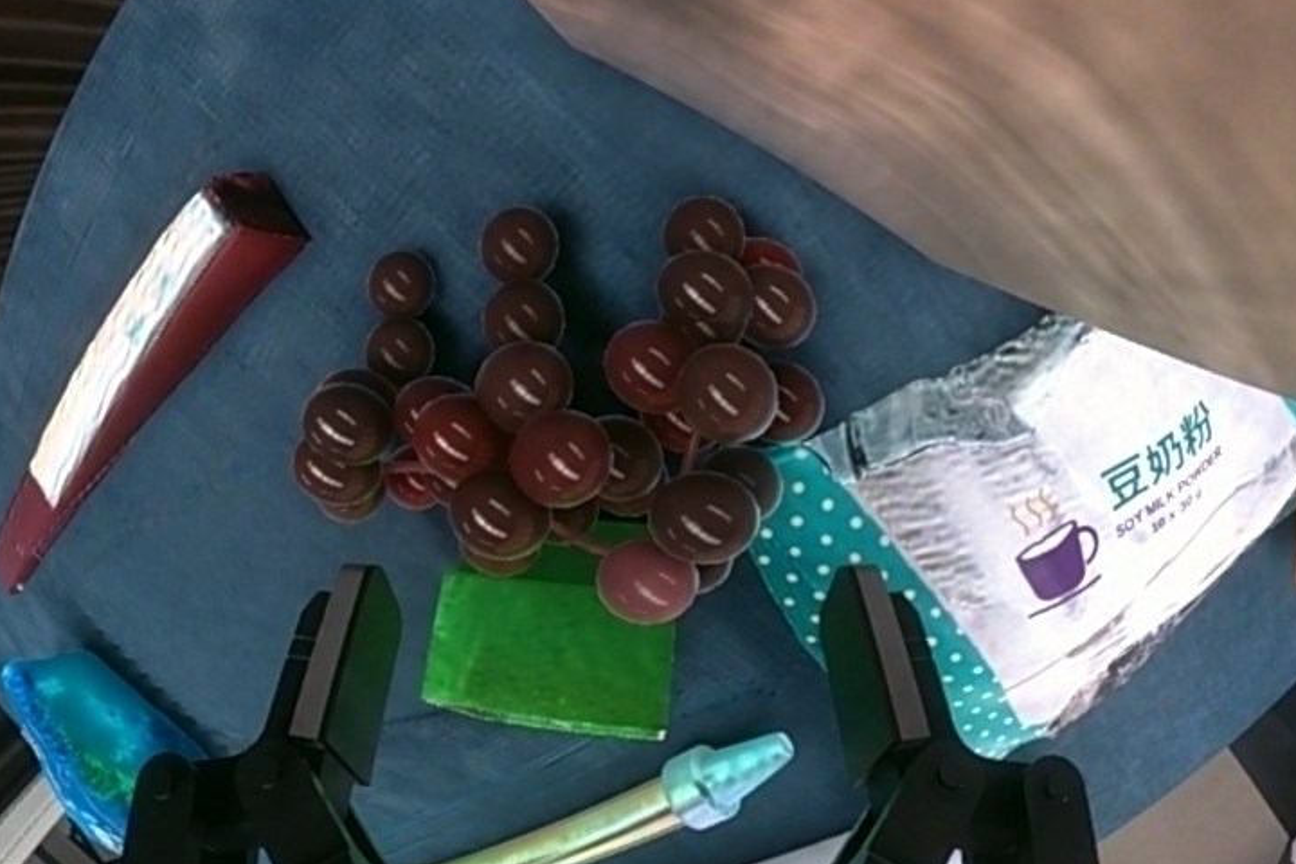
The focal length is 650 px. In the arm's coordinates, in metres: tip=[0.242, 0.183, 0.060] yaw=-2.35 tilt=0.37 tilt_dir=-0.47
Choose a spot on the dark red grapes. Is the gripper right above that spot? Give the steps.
Dark red grapes: at (528, 429)
Spot straight below the gripper: (629, 488)
Gap right in the picture ≈ -0.017 m
Gap up in the picture ≈ 0.027 m
Picture right, in the arm's axes = (cos(yaw), sin(yaw)) = (cos(-2.35), sin(-2.35)) = (-0.703, -0.711)
Picture up, in the arm's axes = (-sin(yaw), cos(yaw)) = (0.711, -0.703)
Move = gap right * picture right + gap up * picture up = -0.017 * (-0.703, -0.711) + 0.027 * (0.711, -0.703) = (0.031, -0.007) m
Goal = tip + move = (0.242, 0.183) + (0.031, -0.007) = (0.273, 0.176) m
Distance to move = sqrt(0.031^2 + (-0.007)^2) = 0.032 m
Lined up (within 0.02 m)? 0.032 >= 0.02, so no
